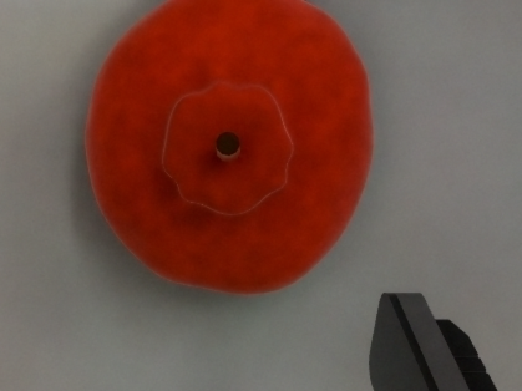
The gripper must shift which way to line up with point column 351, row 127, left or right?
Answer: Right.
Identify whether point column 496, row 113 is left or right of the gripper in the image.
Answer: Right.
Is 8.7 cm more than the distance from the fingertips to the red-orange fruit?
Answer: Yes.
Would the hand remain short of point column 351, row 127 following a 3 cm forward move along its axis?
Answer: Yes.
